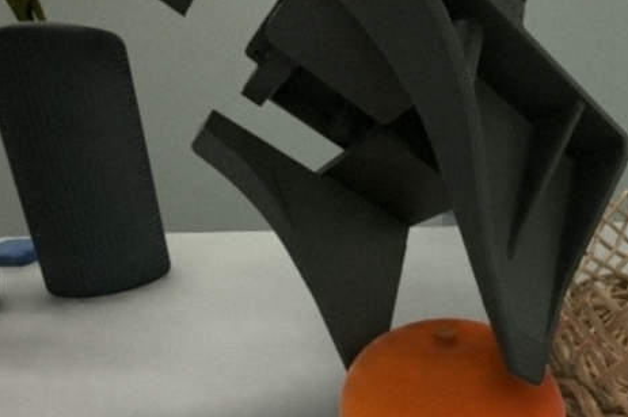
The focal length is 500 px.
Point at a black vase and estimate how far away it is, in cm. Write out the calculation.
Position in the image: (94, 179)
Edge pixels: (42, 21), (122, 292)
Size in the image = √((122 − 42)² + (292 − 21)²) = 283 px
Physical size ≈ 19.0 cm
Distance from the camera = focal length × physical size / size in the image = 500 × 19.0 / 283 = 33.6 cm
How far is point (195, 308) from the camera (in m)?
0.35
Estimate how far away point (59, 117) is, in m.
0.34
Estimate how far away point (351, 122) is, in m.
0.20
